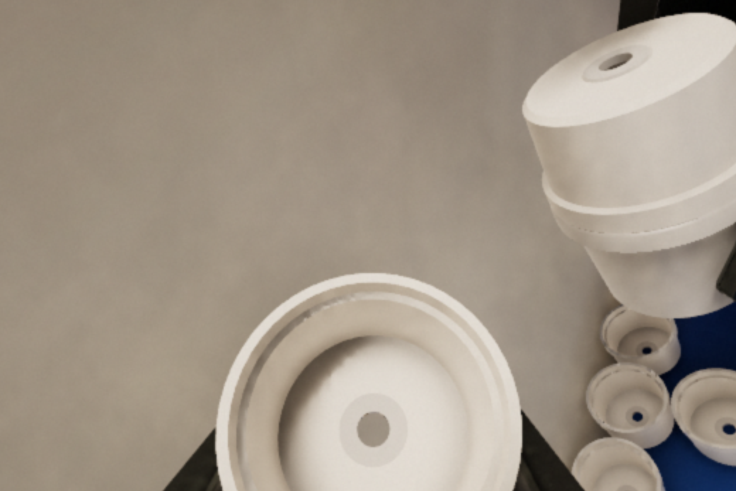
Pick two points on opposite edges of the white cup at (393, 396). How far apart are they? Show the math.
True span ≈ 5.0 cm
Opposite edges: (222, 396), (518, 396)
Apparent span = 518 - 222 = 296 px
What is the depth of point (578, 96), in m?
0.10
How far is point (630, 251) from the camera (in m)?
0.11
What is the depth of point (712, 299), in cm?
11.7
